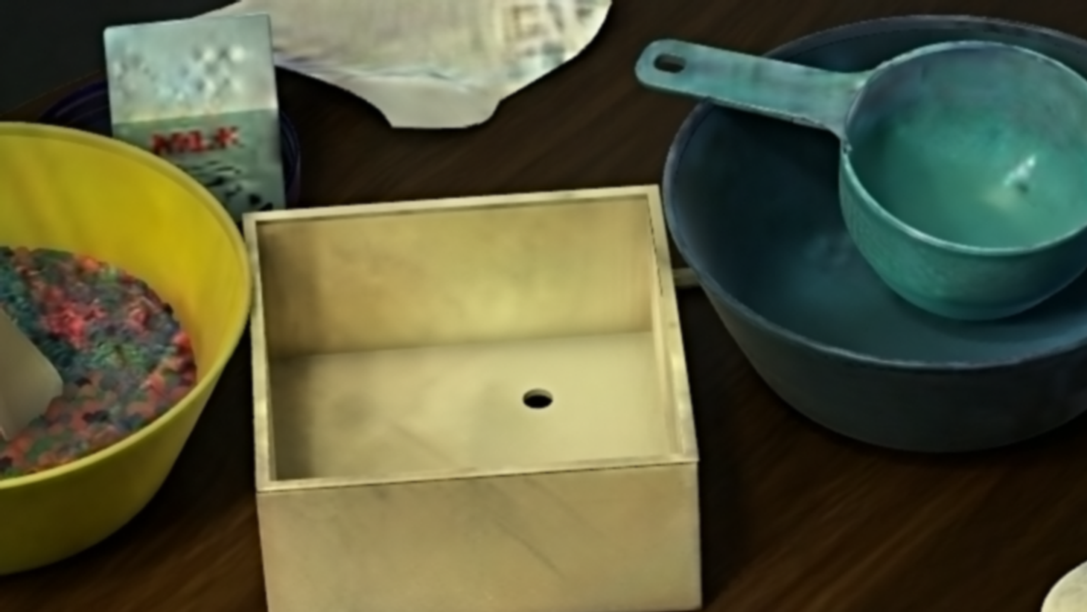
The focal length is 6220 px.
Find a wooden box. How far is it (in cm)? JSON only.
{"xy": [367, 466], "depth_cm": 194.0}
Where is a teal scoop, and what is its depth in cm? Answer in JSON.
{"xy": [962, 166], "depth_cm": 201.8}
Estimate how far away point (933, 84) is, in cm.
200.1
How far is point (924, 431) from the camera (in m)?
1.919
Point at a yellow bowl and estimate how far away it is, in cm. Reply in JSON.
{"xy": [111, 184], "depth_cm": 196.8}
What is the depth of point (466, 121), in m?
2.066
